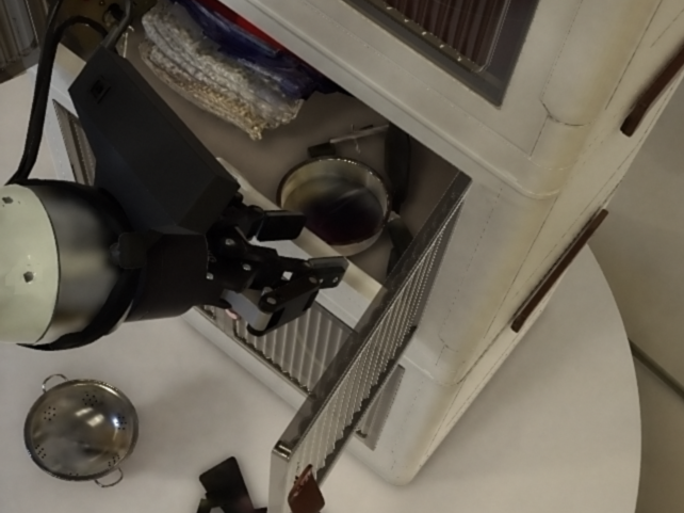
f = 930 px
**What's the actual width across the small colander (inches)?**
About 4.0 in

**Which of the small colander or the folded cloth @ (199, 68) is the shorter distance from the camera?**
The folded cloth

